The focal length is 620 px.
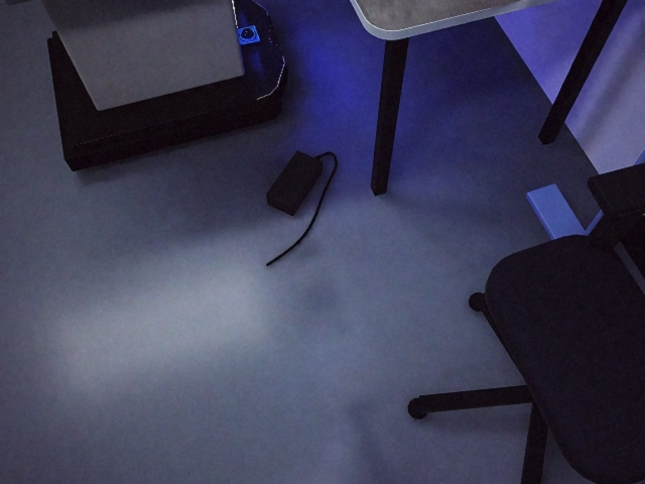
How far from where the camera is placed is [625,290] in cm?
127.9

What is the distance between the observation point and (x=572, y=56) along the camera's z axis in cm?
193.6

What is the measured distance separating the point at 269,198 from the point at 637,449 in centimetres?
117.5

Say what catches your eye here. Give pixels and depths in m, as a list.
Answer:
- charger (300, 174): 1.926 m

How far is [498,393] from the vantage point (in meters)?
1.55

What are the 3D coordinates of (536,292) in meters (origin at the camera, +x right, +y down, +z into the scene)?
(0.438, 0.104, 1.279)

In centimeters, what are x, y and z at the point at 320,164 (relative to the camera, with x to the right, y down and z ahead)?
(-0.5, -24.0, 194.6)

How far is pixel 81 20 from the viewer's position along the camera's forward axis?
163.8cm

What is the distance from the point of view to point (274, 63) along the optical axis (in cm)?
202.1

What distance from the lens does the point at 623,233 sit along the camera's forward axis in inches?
51.60

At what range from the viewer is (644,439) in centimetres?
114.1

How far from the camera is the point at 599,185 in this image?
1140 millimetres

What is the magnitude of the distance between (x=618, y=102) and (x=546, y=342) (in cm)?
92.0

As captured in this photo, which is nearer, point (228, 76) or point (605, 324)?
point (605, 324)

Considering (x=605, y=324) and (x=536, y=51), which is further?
(x=536, y=51)

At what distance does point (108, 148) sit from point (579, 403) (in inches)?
58.30

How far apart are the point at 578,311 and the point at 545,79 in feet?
3.69

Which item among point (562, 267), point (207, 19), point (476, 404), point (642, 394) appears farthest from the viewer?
point (207, 19)
